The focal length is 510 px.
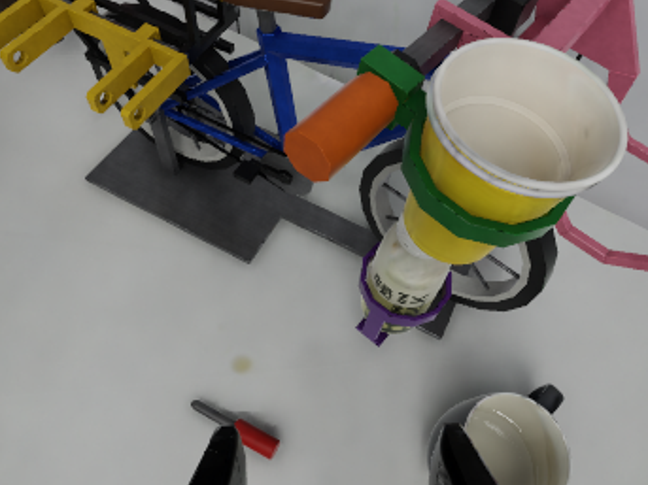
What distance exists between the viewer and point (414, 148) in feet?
0.684

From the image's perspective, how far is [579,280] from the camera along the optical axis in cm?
53.6

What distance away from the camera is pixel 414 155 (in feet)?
0.678

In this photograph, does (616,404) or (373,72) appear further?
(616,404)

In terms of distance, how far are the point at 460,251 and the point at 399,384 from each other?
26.2cm

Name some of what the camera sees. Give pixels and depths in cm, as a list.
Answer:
- cradle (597, 23): 29.0 cm
- yellow bracket (152, 99): 35.1 cm
- bike (199, 174): 55.4 cm
- cup holder (424, 191): 20.3 cm
- grip (329, 134): 19.6 cm
- paper cup (528, 99): 22.0 cm

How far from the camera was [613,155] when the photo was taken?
0.180 m

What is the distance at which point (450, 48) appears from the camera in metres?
0.249

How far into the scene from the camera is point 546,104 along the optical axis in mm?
217

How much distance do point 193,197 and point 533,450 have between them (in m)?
0.398

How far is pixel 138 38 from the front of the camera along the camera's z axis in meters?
0.370

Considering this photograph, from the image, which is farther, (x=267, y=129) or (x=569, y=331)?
(x=267, y=129)

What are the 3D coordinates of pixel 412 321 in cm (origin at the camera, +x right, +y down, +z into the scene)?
(6.7, 6.0, 38.5)

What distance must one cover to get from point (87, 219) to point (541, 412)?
456 mm

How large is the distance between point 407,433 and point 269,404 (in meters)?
0.122

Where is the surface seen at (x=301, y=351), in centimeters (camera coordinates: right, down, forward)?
(-2.1, 10.1, 47.3)

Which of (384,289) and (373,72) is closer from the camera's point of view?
(373,72)

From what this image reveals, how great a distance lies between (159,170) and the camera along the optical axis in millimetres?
552
